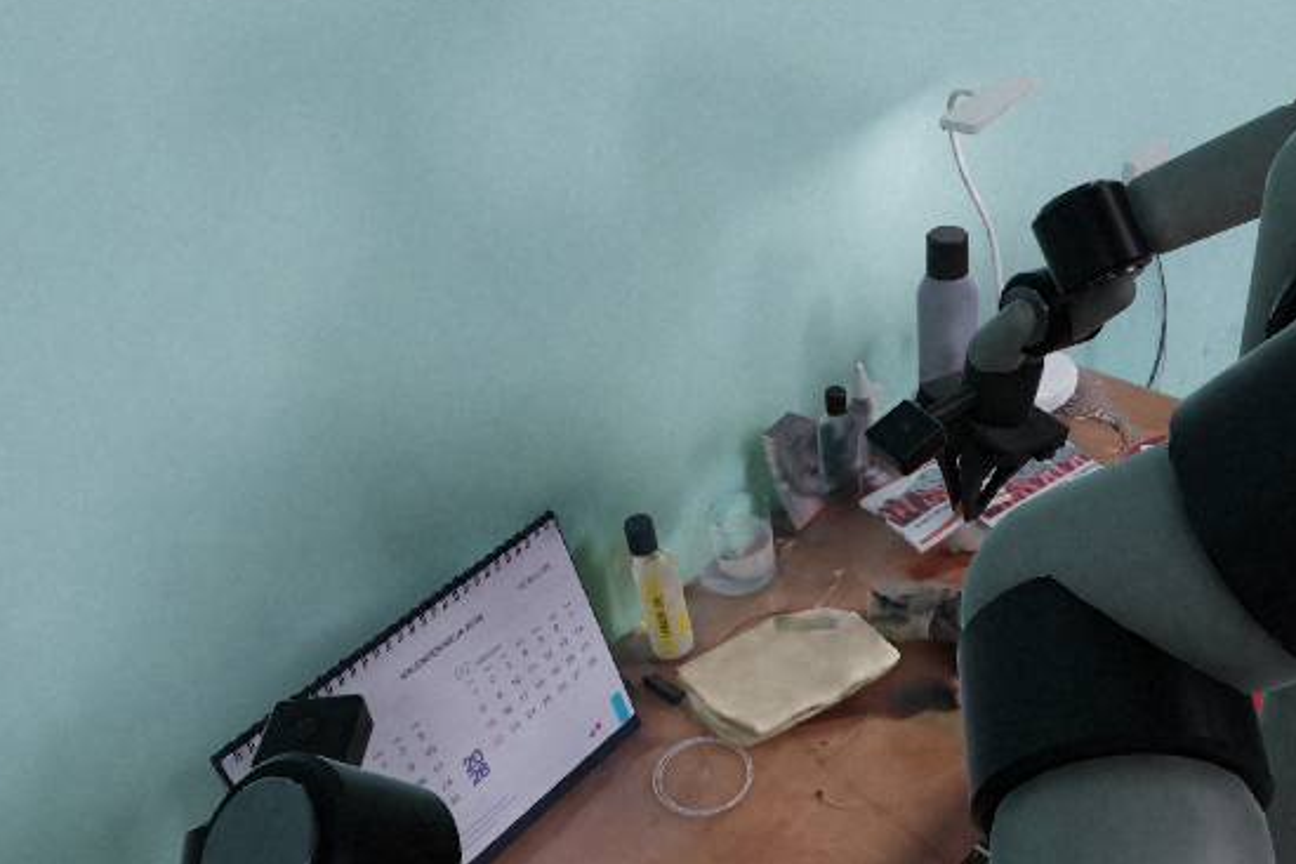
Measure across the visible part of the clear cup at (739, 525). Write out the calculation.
True size ~ 7.0 cm
Edge pixels: (736, 494), (745, 579)
Size in the image = sqrt((745 - 736)**2 + (579 - 494)**2) = 85 px
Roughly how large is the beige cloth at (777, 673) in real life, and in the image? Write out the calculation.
True size ~ 15.2 cm
Edge pixels: (693, 719), (869, 625)
Size in the image = sqrt((869 - 693)**2 + (719 - 625)**2) = 200 px
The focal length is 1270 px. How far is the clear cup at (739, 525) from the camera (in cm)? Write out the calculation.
Depth = focal length * true size / size in the image = 1270 * 7.0 / 85 = 104.6 cm
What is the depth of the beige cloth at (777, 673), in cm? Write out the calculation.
Depth = focal length * true size / size in the image = 1270 * 15.2 / 200 = 96.5 cm
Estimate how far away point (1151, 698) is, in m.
0.349
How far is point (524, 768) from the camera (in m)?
0.848
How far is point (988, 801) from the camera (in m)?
0.369
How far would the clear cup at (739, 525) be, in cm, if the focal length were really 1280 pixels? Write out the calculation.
Depth = focal length * true size / size in the image = 1280 * 7.0 / 85 = 105.4 cm
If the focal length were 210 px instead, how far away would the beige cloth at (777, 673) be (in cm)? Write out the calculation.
Depth = focal length * true size / size in the image = 210 * 15.2 / 200 = 16.0 cm
